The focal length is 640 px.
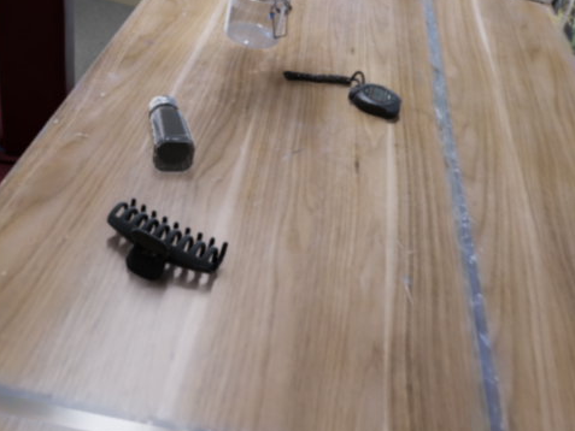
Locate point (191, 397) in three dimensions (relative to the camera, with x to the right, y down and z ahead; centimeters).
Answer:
(-7.4, 14.0, 49.5)

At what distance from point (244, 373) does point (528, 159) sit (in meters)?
0.528

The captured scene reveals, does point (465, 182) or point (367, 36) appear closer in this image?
point (465, 182)

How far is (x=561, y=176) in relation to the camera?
0.840m

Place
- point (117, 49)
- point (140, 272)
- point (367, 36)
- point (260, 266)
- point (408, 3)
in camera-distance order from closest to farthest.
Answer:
point (140, 272) → point (260, 266) → point (117, 49) → point (367, 36) → point (408, 3)

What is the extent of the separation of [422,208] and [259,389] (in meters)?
0.313

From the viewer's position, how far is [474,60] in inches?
41.18

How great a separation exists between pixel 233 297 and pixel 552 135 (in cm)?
57.7

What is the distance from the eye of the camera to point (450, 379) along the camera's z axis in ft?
1.838

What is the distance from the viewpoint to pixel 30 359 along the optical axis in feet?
1.609

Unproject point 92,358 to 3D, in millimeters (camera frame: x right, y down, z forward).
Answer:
(-153, 112, 502)

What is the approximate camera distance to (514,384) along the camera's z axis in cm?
57.1

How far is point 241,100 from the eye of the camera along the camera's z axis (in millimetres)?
816

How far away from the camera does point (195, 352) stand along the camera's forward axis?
1.727 feet

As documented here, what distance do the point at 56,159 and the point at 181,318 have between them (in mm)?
238

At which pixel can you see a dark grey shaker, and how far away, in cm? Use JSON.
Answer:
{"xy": [172, 136], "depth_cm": 65.9}

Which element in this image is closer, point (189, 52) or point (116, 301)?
point (116, 301)

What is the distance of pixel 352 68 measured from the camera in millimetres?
942
